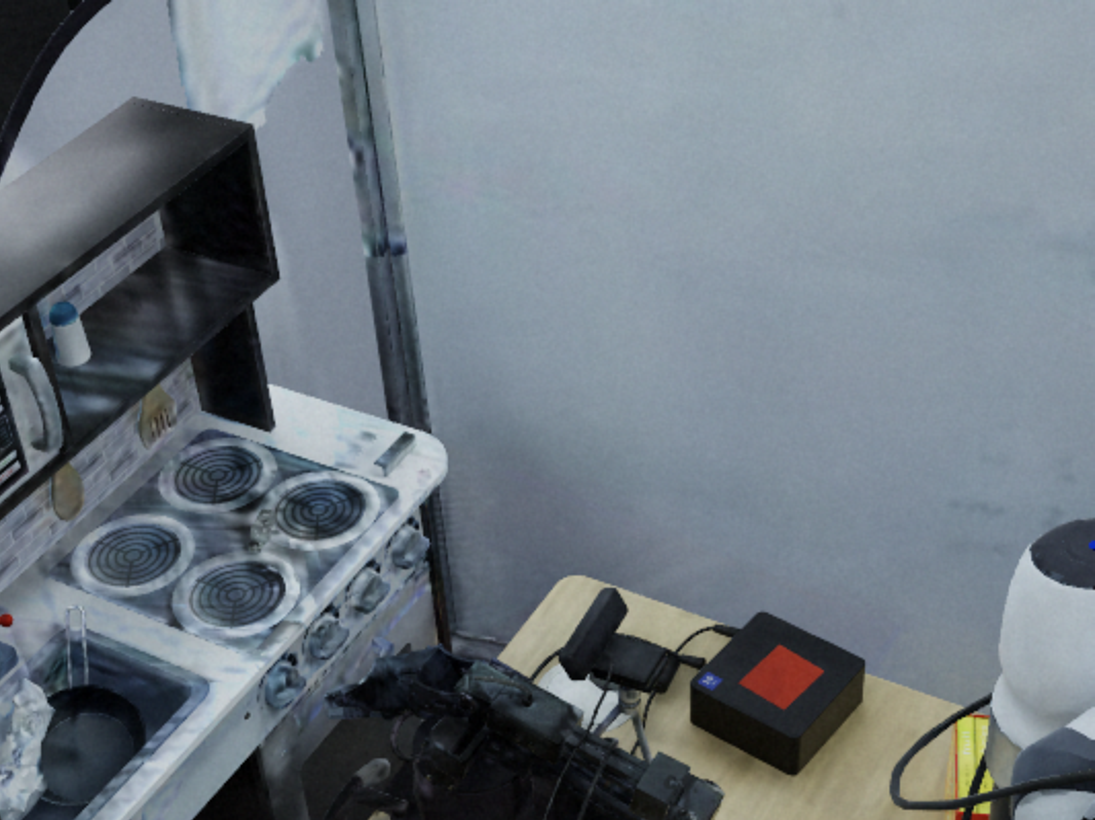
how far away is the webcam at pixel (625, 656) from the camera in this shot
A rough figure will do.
Approximately 1.6 m.
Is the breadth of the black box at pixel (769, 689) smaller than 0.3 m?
Yep.
